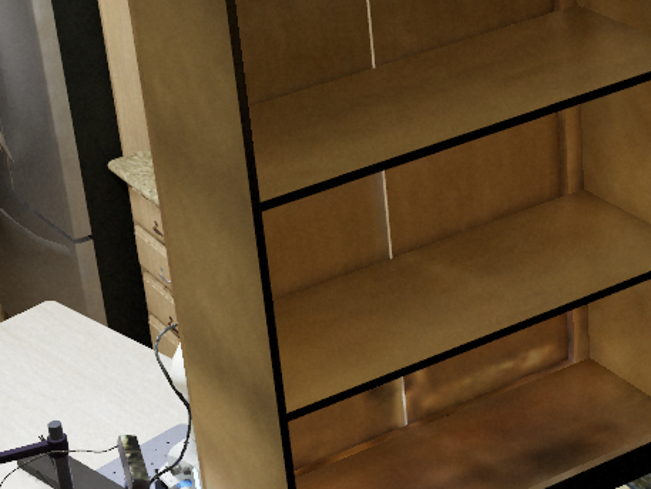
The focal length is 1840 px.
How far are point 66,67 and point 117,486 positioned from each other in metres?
1.714

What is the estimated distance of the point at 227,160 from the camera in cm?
238.6

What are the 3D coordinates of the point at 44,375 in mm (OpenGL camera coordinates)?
(-683, -319, -4478)

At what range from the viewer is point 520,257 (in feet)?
9.356

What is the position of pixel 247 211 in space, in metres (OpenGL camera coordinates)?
(-0.101, 0.042, -2.381)

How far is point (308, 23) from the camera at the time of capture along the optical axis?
268.2 cm

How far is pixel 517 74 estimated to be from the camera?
2.667 m

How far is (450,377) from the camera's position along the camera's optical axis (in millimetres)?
3066

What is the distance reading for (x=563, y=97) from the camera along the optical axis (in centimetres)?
257.6

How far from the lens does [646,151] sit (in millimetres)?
2862

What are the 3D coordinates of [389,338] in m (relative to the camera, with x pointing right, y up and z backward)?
(0.093, -0.136, -2.666)

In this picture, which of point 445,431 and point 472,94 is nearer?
point 472,94

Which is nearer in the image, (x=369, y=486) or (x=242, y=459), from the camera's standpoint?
(x=242, y=459)

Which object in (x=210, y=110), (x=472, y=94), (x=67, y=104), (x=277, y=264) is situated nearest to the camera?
(x=210, y=110)

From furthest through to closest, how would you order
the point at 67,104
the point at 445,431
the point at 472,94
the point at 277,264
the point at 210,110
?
the point at 67,104 → the point at 445,431 → the point at 277,264 → the point at 472,94 → the point at 210,110

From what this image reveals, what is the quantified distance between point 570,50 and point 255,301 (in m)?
0.646

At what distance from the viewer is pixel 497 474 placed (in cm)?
290.1

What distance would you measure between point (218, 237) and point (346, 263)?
41.9 cm

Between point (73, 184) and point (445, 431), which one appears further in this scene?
point (73, 184)

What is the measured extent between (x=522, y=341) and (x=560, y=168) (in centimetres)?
30.7

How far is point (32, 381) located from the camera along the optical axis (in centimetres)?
445.9

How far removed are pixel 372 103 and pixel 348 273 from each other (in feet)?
1.165

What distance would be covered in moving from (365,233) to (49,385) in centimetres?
176.2
